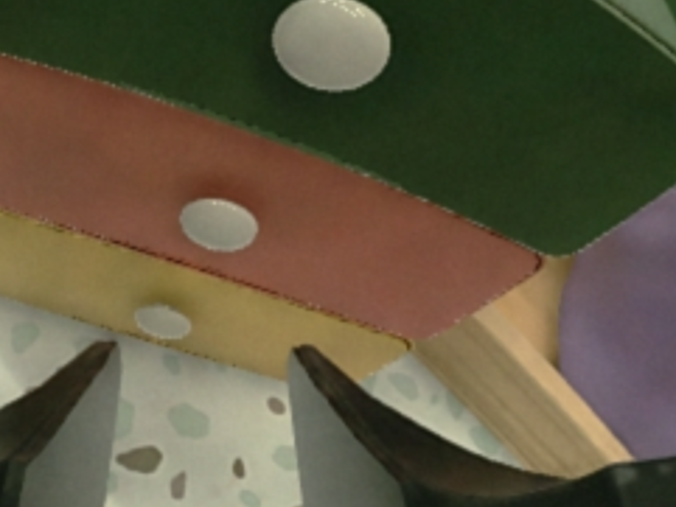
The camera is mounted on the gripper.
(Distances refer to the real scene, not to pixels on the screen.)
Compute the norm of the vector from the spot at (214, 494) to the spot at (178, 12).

201 mm

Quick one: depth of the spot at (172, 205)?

175 mm

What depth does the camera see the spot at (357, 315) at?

220 mm

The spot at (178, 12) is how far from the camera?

114 mm

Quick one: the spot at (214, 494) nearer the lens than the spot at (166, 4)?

no

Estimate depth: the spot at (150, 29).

118 mm

